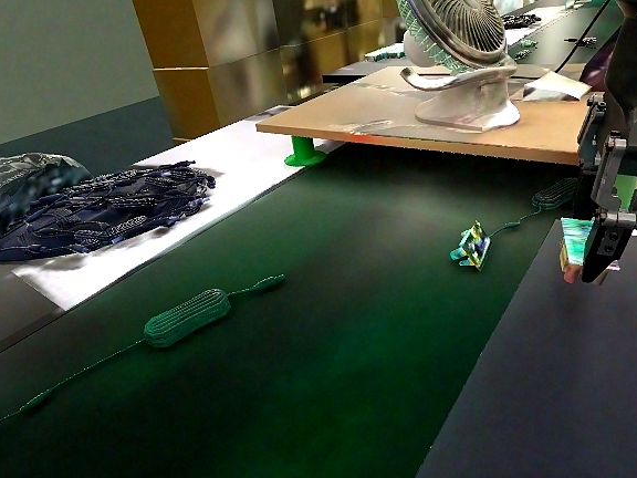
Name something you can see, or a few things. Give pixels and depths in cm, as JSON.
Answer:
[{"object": "small grey fan", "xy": [487, 99], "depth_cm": 57.2}]

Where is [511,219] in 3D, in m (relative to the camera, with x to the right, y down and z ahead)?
(0.243, -0.025, 0.535)

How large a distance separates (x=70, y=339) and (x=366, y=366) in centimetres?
31.5

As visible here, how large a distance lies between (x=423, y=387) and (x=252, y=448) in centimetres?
13.7

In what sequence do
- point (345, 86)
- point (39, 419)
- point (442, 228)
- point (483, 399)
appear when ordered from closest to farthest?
1. point (483, 399)
2. point (39, 419)
3. point (442, 228)
4. point (345, 86)

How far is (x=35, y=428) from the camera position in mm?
365

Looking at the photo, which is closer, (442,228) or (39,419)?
(39,419)

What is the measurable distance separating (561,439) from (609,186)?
0.521 ft

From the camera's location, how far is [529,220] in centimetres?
52.7

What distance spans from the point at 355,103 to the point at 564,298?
1.784 feet

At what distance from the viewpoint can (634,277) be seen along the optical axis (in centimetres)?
37.4

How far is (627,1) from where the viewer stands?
0.752 feet

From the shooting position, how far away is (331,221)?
600 mm

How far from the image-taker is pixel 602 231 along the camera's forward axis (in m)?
0.282

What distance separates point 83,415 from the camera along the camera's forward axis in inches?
14.55

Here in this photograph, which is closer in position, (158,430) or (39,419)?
(158,430)

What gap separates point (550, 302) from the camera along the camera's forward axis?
363mm

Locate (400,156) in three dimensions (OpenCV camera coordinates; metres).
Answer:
(0.150, -0.149, 0.775)
